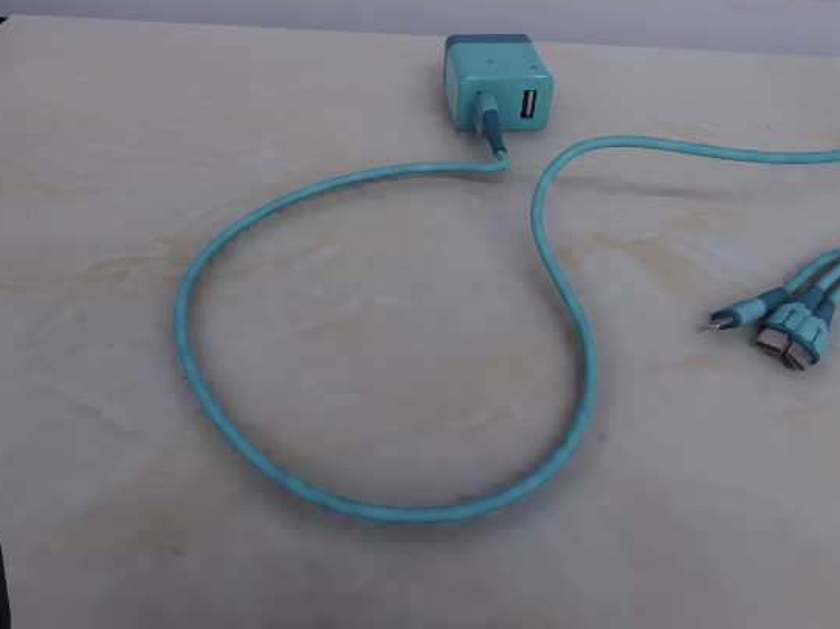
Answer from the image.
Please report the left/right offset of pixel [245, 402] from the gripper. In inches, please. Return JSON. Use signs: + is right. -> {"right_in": -1.9}
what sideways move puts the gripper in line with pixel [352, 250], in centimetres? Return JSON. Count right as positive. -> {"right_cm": -2.3}
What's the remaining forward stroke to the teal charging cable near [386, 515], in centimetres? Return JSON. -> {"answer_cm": 8.2}
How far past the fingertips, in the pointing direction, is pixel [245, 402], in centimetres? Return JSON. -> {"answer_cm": 11.8}
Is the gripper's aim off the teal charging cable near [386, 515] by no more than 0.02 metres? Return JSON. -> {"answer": false}
